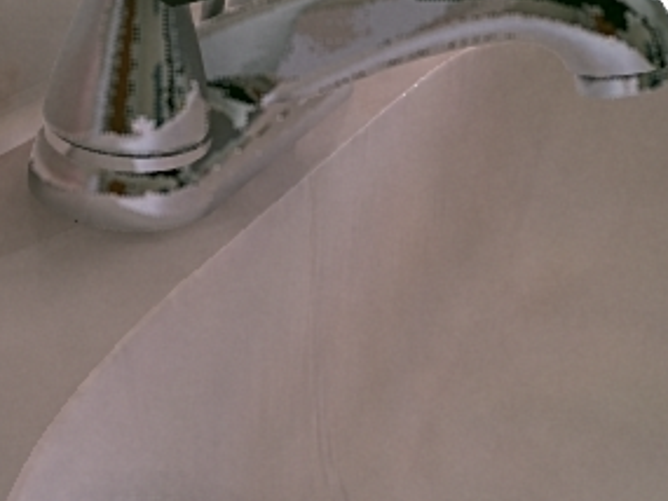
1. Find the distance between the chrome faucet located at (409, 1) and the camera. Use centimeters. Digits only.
27.8
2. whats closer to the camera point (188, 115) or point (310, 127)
point (188, 115)
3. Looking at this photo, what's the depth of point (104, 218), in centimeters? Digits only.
26.3
